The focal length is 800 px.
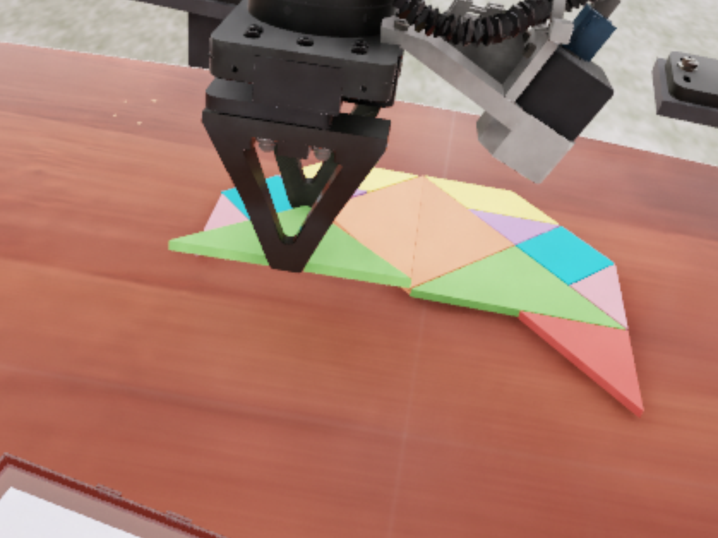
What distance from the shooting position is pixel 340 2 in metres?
0.285

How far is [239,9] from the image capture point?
1.009 feet

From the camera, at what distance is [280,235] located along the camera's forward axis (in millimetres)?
330

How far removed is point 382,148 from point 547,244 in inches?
7.26

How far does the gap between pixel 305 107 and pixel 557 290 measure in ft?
0.625

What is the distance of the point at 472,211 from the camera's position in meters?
0.459

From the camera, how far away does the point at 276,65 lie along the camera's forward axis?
0.899ft

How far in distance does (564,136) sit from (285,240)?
11.8cm

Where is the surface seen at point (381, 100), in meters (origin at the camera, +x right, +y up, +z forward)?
(0.007, 0.058, 0.278)

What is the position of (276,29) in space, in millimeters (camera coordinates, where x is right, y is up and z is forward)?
(-30, 86, 290)

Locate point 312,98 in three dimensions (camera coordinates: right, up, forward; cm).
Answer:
(-1.6, 5.9, 27.9)

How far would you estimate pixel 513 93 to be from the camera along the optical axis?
30.6cm

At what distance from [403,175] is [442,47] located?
180mm

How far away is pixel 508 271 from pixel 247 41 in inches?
7.93

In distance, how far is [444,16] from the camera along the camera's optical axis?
280 millimetres

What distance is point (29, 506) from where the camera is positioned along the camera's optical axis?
278 millimetres

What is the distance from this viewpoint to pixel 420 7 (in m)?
0.279

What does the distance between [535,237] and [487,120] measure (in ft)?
0.450
